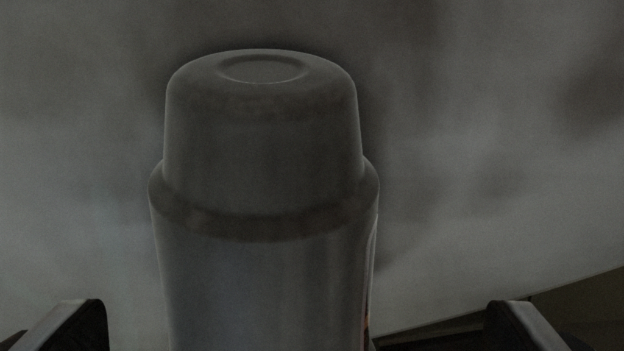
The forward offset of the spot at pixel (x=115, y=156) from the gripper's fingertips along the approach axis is 0.6 in.
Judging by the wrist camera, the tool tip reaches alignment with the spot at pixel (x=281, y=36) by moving up.
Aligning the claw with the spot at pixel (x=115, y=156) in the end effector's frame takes 1.5 in left and 1.2 in up.
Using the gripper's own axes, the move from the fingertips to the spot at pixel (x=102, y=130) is 1.6 in left, 1.4 in up and 0.6 in forward.
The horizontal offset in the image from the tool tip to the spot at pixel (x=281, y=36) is 0.1 in left.
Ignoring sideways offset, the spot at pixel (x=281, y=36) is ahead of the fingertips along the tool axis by 0.3 in.
